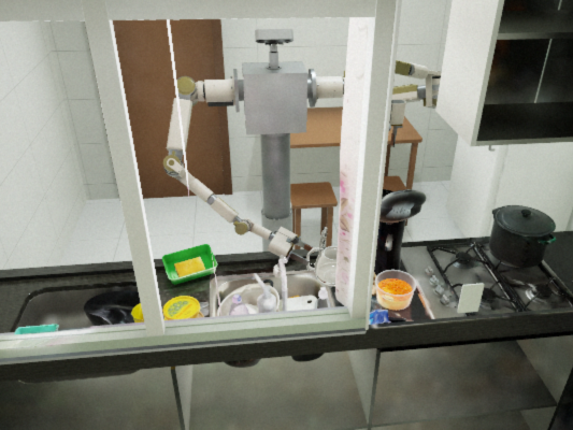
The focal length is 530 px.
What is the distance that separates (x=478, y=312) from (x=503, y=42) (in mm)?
992

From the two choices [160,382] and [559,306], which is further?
[160,382]

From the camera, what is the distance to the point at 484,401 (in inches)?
88.35

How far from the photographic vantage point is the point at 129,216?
1389 mm

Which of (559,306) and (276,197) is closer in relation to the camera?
(559,306)

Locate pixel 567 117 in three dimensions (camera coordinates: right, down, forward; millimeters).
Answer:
(909, -315, 1670)

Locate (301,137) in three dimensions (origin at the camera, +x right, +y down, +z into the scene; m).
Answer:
(0.111, -0.567, 3.833)

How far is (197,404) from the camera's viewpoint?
225.8 cm

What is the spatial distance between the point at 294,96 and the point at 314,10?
1.084 meters

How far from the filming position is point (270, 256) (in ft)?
7.679

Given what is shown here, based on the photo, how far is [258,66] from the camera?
2277 mm

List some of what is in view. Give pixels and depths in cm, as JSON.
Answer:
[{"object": "large pot", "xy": [502, 241], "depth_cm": 215.2}]

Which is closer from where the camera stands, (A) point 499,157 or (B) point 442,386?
(B) point 442,386

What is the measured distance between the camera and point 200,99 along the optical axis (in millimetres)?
2261

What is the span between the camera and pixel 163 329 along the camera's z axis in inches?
63.74

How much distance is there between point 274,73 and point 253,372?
132.2 cm

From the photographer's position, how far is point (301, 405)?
2.243m

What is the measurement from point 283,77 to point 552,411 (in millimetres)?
1861
